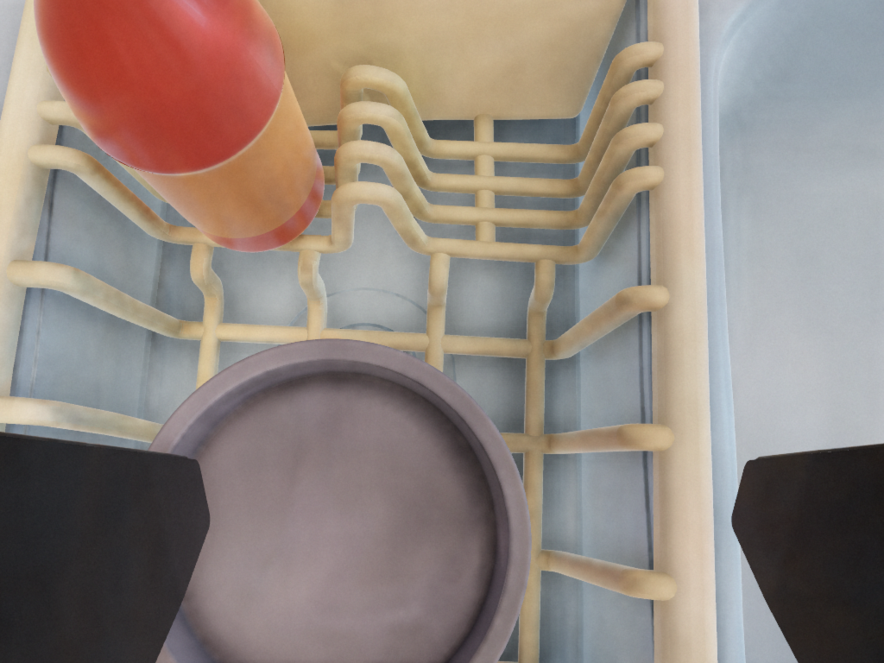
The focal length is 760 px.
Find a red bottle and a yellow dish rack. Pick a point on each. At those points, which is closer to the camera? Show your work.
Red bottle: pixel (197, 73), depth: about 10.6 cm
Yellow dish rack: pixel (356, 83), depth: about 15.8 cm
Comparison: 10.6 < 15.8
Answer: red bottle
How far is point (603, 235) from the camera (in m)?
0.16
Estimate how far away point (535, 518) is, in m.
0.18
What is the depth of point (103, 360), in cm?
17.0
